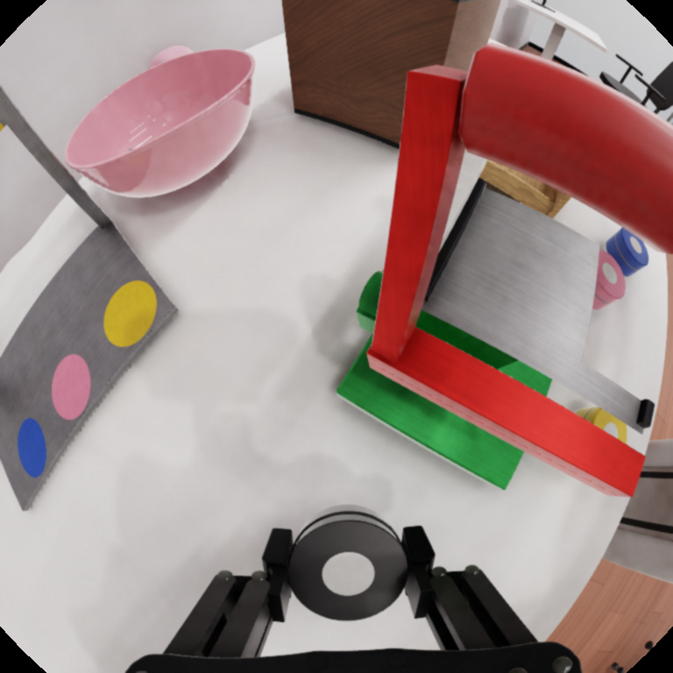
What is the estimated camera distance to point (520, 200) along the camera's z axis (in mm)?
181

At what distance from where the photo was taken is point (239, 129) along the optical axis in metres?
0.16

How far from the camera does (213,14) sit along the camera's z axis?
0.20 metres

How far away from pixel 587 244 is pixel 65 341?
29.5 cm

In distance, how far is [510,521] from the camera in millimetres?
132

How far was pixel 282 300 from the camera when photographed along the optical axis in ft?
0.56

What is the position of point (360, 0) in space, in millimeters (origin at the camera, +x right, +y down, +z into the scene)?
(14, -199, 101)

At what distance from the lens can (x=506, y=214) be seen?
95 mm

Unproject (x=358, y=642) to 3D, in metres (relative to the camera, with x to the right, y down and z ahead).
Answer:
(0.013, 0.175, 0.112)

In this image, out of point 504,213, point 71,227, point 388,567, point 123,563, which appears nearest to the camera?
point 388,567

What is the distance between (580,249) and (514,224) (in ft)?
0.09

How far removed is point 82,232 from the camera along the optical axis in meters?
0.19

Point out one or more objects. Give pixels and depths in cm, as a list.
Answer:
- rack (56, 365): 14.9 cm
- pink bowl (173, 145): 12.8 cm

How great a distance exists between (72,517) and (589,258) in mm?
317

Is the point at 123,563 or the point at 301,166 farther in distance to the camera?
the point at 301,166

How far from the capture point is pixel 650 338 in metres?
0.16

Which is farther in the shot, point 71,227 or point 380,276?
point 71,227

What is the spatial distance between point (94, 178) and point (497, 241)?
0.22 meters
